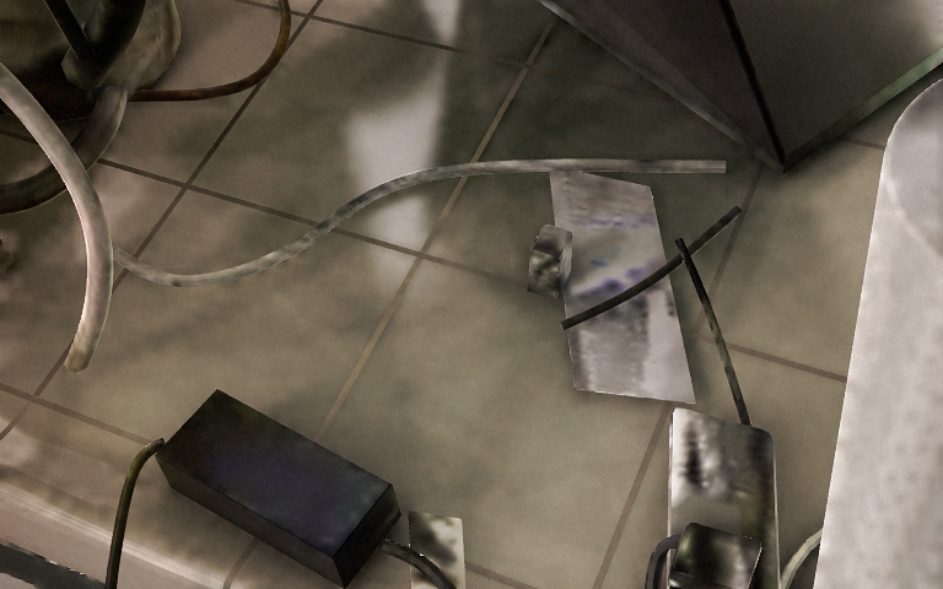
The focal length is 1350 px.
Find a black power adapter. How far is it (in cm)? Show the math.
Location: (217, 439)
Endpoints: (181, 427), (379, 543)
Apparent span = sqrt((379 - 181)^2 + (543 - 427)^2) = 229 px
Real span ≈ 10.9 cm
Distance from the camera = focal length * real span / apparent span = 1350 * 10.9 / 229 = 64.3 cm
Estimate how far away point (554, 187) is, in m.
0.735
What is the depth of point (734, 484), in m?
0.568
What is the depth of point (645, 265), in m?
0.693
